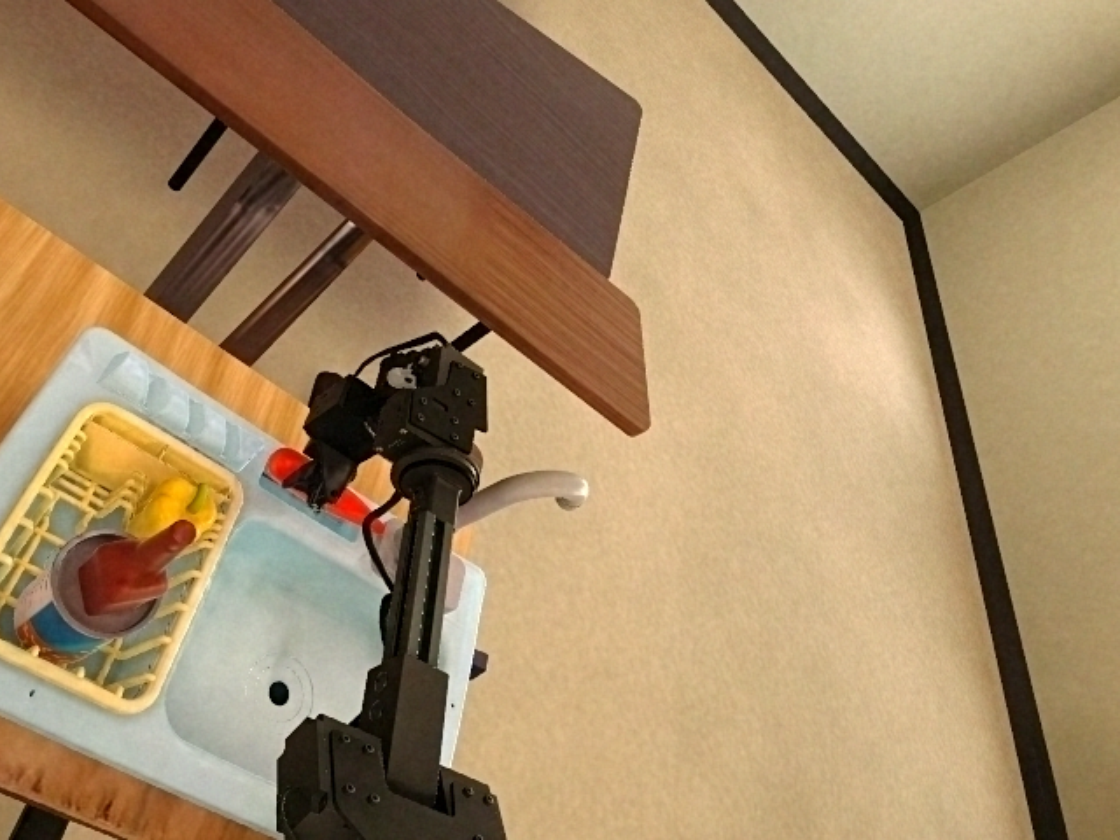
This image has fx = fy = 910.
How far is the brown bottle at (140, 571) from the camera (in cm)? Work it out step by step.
True span: about 3.6 cm
Opposite edges: (130, 539), (149, 599)
Span in pixels = sqrt((149 - 130)^2 + (599 - 539)^2) = 63 px
Depth = focal length * true span / span in pixels = 910 * 3.6 / 63 = 52.0 cm
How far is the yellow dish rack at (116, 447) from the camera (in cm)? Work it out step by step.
True span: about 18.1 cm
Opposite edges: (41, 676), (164, 432)
Span in pixels = sqrt((164 - 41)^2 + (676 - 432)^2) = 273 px
Depth = focal length * true span / span in pixels = 910 * 18.1 / 273 = 60.3 cm
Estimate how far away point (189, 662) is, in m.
0.651
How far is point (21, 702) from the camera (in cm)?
51.5
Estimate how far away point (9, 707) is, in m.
0.511
